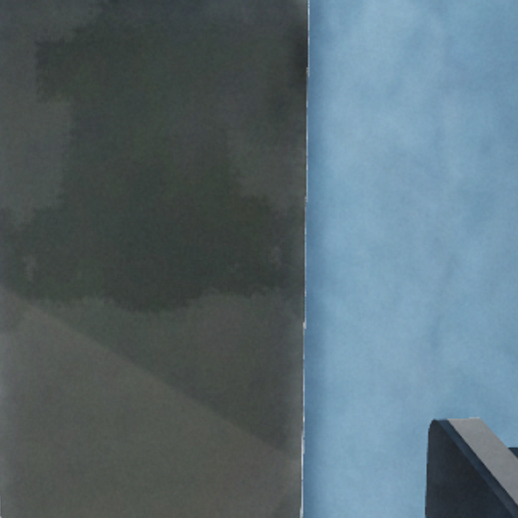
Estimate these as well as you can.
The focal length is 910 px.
Q1. The spot at pixel 23,510 within 10 cm of the fingers' ends? Reply YES or NO.
A1. YES.

Q2. what correction lines the end effector up with the spot at pixel 278,116? horizontal and vertical
Use cm. A rough figure will do.
A2. Right by 3 cm / up by 5 cm.

Q3. My fingers need to get to the spot at pixel 95,159. Left or right, up or down, forward or back, by how much each, in cm? A rough figure will do.
A3. Left by 1 cm / up by 5 cm / forward by 6 cm.

